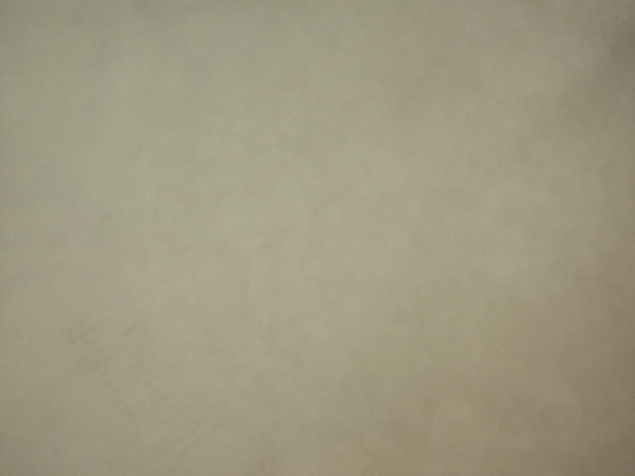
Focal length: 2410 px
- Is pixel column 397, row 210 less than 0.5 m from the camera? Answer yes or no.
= No.
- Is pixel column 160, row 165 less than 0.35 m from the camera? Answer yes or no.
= No.
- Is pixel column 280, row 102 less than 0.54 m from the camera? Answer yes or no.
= No.
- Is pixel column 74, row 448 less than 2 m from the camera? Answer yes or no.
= Yes.
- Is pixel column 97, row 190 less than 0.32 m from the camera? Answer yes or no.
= No.
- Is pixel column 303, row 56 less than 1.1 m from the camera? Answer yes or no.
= Yes.
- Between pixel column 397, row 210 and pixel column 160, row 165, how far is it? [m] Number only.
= 0.079
